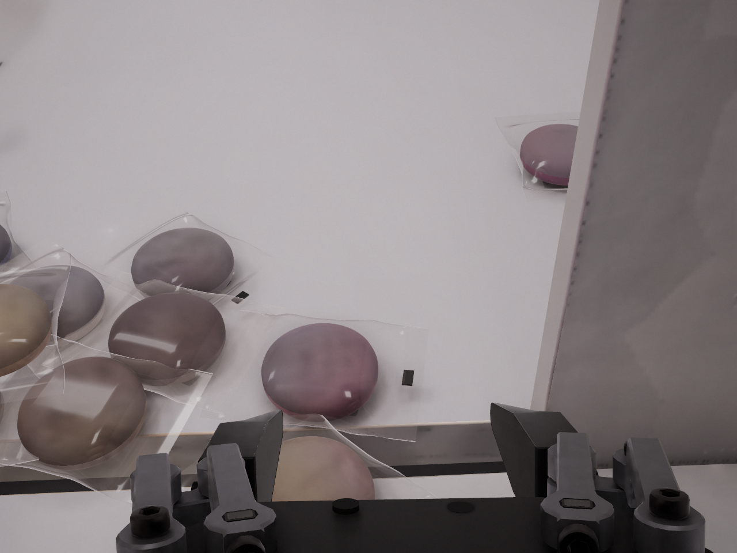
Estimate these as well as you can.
Q: Give me the range from the camera to the spot at pixel [518, 431]. Reply in plain English.
A: Roughly 7.5 inches.
Q: What's the camera's distance to the spot at pixel [48, 107]? Reply in plain English.
A: That's 19.3 inches.
Q: The spot at pixel [464, 379] or the spot at pixel [567, 408]: which one is nearer the camera? Reply in plain English.
A: Looks like the spot at pixel [567, 408].
Q: Tell me which of the spot at pixel [269, 165] and the spot at pixel [587, 130] is more distant from the lens. Reply in plain English.
A: The spot at pixel [269, 165], it's more distant.
Q: What distance is the spot at pixel [361, 6] from the camera at? Reply in plain English.
A: 23.3 inches or so.
